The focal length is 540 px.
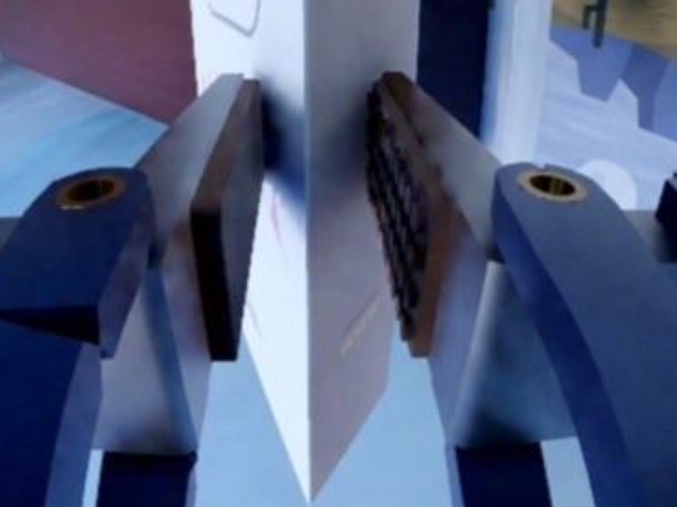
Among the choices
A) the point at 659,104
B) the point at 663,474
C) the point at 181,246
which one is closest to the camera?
the point at 663,474

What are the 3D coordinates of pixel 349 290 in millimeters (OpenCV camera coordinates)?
(2, 7, 108)

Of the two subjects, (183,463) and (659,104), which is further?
(659,104)

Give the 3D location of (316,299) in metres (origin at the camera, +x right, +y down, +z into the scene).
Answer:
(-0.004, 0.008, 0.094)

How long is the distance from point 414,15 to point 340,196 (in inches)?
1.69

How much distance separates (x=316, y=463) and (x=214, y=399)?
0.486 feet

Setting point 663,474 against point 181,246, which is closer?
point 663,474

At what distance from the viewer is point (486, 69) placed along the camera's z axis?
246 millimetres

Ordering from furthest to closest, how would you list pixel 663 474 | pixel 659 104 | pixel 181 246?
pixel 659 104, pixel 181 246, pixel 663 474

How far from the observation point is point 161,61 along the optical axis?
400mm

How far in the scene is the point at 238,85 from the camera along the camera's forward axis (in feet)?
0.287

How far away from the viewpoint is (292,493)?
0.709 feet

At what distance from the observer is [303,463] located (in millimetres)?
121

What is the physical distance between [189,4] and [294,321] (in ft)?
1.056

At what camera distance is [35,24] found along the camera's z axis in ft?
1.632

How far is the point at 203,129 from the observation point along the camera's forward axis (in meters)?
0.066

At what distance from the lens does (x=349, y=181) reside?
3.67 inches

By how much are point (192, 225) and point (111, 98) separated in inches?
19.76

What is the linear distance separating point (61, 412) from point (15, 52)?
2.392ft

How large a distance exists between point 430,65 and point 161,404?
0.839 feet

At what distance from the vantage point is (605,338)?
0.084ft

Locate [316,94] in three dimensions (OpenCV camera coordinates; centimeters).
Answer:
(-0.3, -2.3, 7.5)
